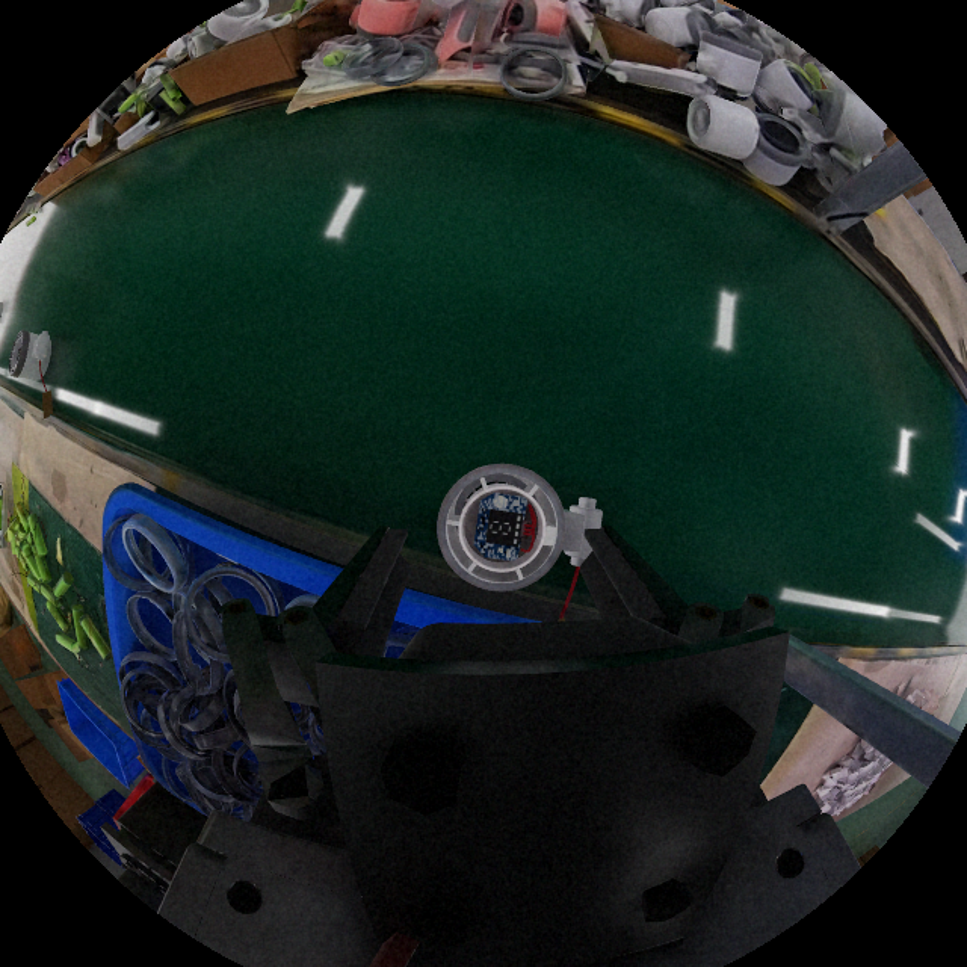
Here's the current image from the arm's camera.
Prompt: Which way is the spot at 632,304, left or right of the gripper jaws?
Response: right

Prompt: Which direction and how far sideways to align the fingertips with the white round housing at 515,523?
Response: 10 millimetres right

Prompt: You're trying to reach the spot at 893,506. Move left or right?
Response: right

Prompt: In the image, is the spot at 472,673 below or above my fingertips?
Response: below

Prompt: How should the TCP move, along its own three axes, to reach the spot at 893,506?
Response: 424 millimetres right, 16 millimetres down, 57 millimetres forward

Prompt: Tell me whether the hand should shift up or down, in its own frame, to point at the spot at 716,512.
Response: down

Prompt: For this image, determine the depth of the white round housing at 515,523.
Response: 170 millimetres

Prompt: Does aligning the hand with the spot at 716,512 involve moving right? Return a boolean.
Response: true

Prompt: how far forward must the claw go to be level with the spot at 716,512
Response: 59 millimetres

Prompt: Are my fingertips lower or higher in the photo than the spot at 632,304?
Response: lower

